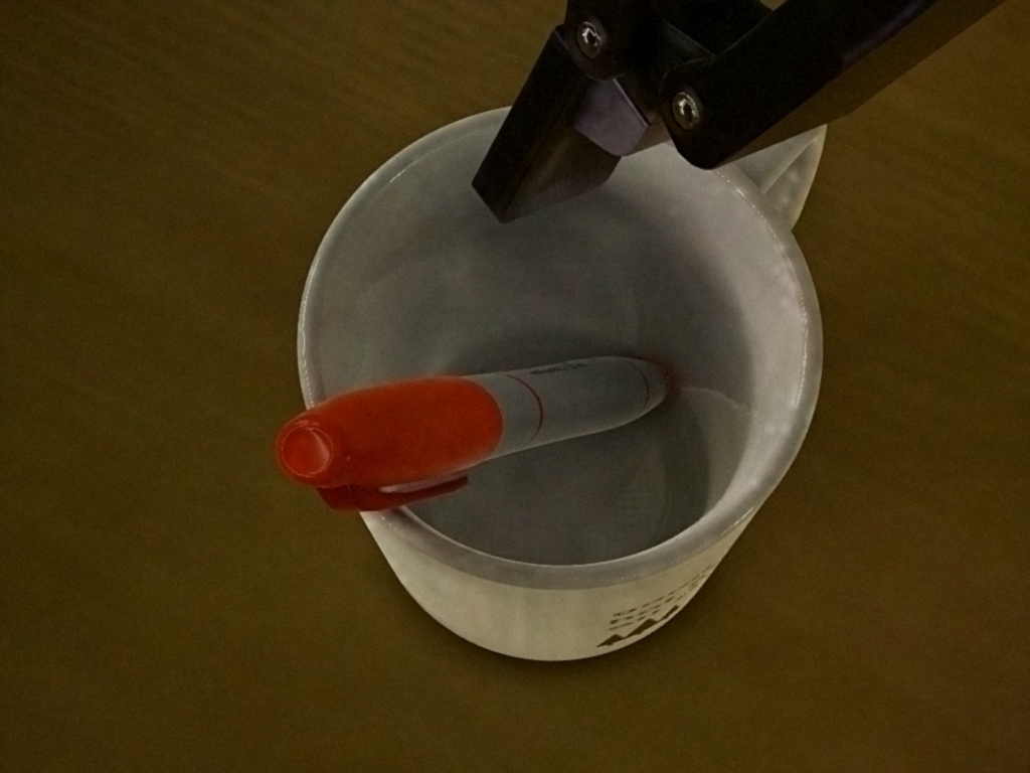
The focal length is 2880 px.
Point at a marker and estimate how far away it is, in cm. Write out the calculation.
Location: (537, 407)
Edge pixels: (559, 363), (577, 436)
Apparent span = √((577 - 559)² + (436 - 363)²) = 75 px
True span ≈ 1.5 cm
Depth = focal length · true span / apparent span = 2880 · 1.5 / 75 = 57.6 cm
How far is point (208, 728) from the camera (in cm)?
58.8
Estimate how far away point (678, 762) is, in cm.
58.6
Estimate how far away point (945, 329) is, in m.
0.621
